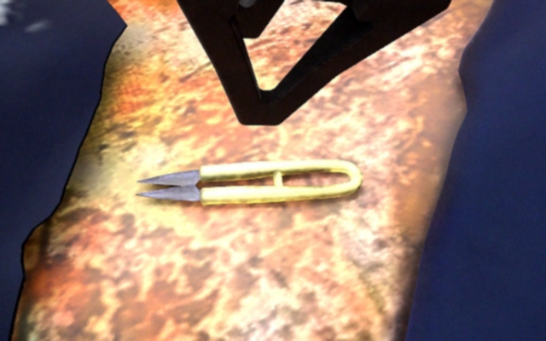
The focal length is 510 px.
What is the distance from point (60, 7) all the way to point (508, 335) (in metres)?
0.251

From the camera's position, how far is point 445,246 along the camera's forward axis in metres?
0.221

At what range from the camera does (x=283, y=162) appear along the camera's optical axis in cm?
25.1

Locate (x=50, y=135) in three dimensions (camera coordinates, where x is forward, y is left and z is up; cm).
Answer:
(22.1, 9.5, 1.5)

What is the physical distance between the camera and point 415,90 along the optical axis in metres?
0.292

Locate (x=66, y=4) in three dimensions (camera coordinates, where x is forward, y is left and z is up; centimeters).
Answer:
(26.4, 10.6, 8.5)

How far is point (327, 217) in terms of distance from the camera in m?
0.241

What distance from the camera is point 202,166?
0.246m

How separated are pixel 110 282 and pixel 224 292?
0.159 feet

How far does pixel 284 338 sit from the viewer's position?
208 mm

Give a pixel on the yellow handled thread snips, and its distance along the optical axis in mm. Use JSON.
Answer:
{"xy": [291, 166], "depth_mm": 250}

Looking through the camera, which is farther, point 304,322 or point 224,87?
point 304,322

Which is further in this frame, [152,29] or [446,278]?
[152,29]

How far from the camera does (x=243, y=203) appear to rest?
0.794ft

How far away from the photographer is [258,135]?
267mm

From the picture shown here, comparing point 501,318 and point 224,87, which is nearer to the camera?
point 224,87

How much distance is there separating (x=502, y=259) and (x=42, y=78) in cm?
21.3

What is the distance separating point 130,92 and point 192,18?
170mm
